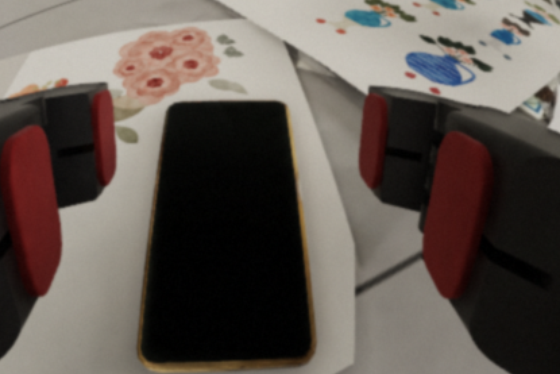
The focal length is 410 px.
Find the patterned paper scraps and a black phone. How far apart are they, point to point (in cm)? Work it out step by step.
Patterned paper scraps: at (532, 105), depth ≈ 27.7 cm
Black phone: at (221, 258), depth ≈ 19.0 cm
Offset across the image ≈ 29.1 cm
Depth offset = 27.7 − 19.0 = 8.7 cm
Distance = √(offset across the image² + depth offset²) = √(29.1² + 8.7²) = 30.4 cm
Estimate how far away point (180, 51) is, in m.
0.301
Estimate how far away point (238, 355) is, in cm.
16.5
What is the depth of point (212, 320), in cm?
17.3
